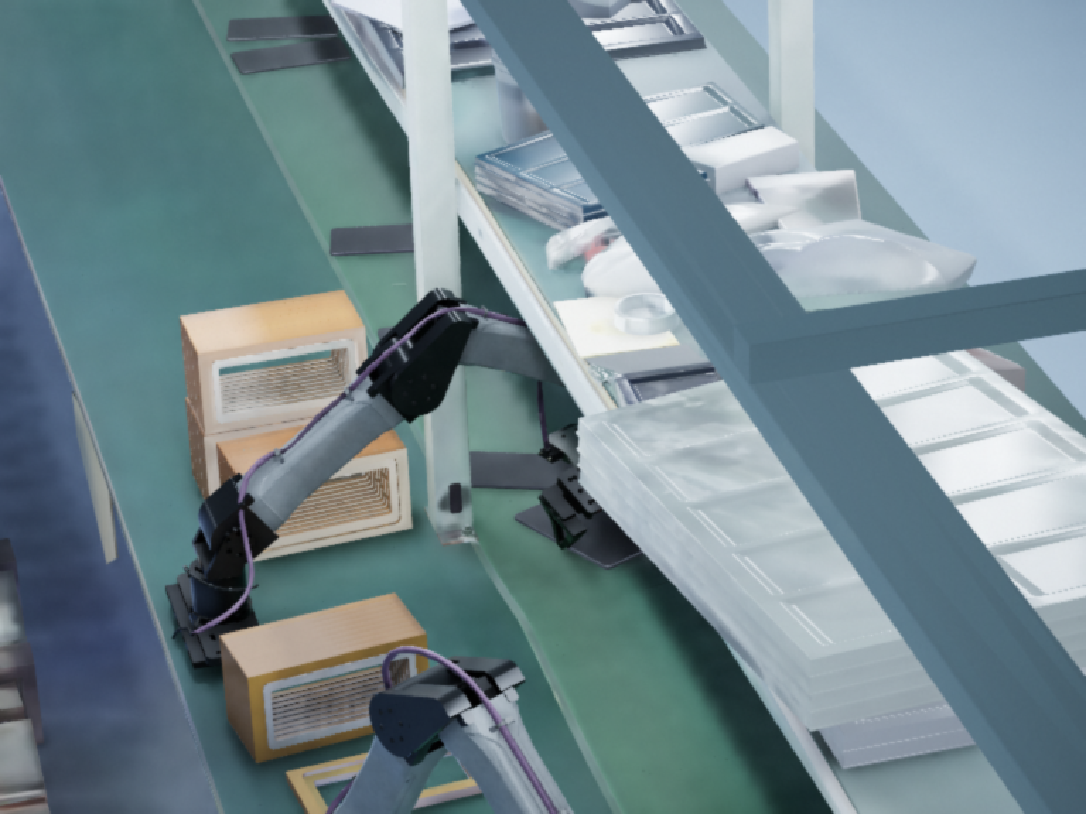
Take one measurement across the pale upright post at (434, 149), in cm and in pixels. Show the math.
Actual span ≈ 5.3 cm
Endpoints: (408, 151), (453, 148)
Apparent span = √((453 − 408)² + (151 − 148)²) = 45 px
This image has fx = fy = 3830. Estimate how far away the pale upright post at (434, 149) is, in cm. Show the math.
Distance from the camera = focal length × actual span ÷ apparent span = 3830 × 5.3 ÷ 45 = 451.1 cm
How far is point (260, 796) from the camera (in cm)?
402.9
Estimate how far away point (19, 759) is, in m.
5.26
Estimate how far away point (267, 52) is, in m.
5.88
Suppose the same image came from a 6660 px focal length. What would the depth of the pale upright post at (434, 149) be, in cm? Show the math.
Distance from the camera = focal length × actual span ÷ apparent span = 6660 × 5.3 ÷ 45 = 784.4 cm
